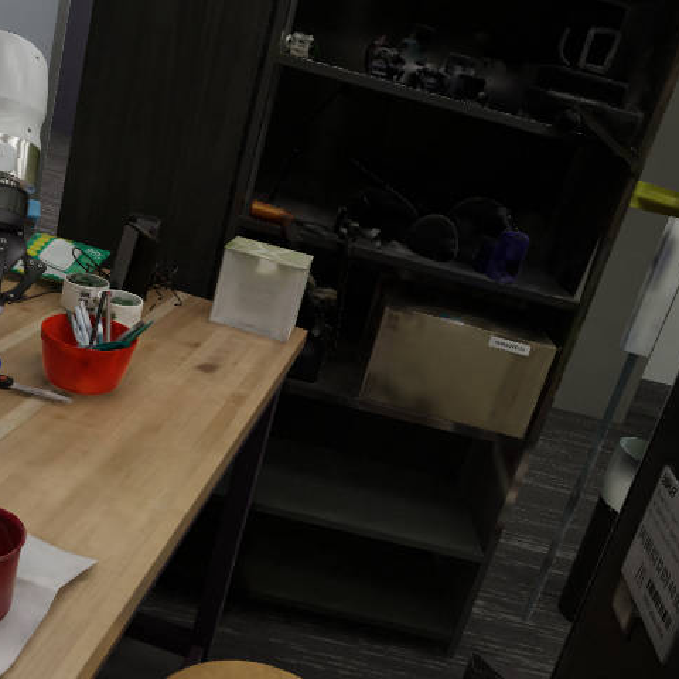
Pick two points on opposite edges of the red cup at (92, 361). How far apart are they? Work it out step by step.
Actual size ≈ 12.5 cm
Edge pixels: (41, 344), (125, 373)
Size in the image = √((125 − 41)² + (373 − 344)²) = 89 px
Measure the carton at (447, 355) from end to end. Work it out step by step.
Actual size ≈ 50.6 cm
Edge pixels: (362, 333), (544, 380)
Size in the image = √((544 − 362)² + (380 − 333)²) = 188 px
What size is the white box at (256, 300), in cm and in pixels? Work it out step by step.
Actual size ≈ 18.0 cm
Edge pixels: (248, 330), (271, 245)
Size in the image = √((271 − 248)² + (330 − 245)²) = 88 px
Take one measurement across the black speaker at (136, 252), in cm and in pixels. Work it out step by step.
Actual size ≈ 11.7 cm
Edge pixels: (125, 291), (144, 229)
Size in the image = √((144 − 125)² + (291 − 229)²) = 65 px
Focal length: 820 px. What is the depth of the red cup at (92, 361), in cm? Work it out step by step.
Distance = focal length × actual size / size in the image = 820 × 12.5 / 89 = 115.2 cm
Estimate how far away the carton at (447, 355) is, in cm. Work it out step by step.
Distance = focal length × actual size / size in the image = 820 × 50.6 / 188 = 220.7 cm
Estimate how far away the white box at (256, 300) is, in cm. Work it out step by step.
Distance = focal length × actual size / size in the image = 820 × 18.0 / 88 = 167.7 cm
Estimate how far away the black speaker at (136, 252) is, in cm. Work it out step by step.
Distance = focal length × actual size / size in the image = 820 × 11.7 / 65 = 147.6 cm
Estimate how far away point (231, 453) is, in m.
1.18
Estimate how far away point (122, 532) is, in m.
0.90
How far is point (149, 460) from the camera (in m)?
1.06
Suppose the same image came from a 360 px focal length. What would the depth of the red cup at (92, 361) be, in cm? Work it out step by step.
Distance = focal length × actual size / size in the image = 360 × 12.5 / 89 = 50.6 cm
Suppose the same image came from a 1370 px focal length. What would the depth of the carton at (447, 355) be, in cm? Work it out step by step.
Distance = focal length × actual size / size in the image = 1370 × 50.6 / 188 = 368.7 cm
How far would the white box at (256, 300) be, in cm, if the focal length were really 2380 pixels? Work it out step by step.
Distance = focal length × actual size / size in the image = 2380 × 18.0 / 88 = 486.8 cm
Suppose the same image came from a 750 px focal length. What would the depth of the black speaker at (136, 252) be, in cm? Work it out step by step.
Distance = focal length × actual size / size in the image = 750 × 11.7 / 65 = 135.0 cm
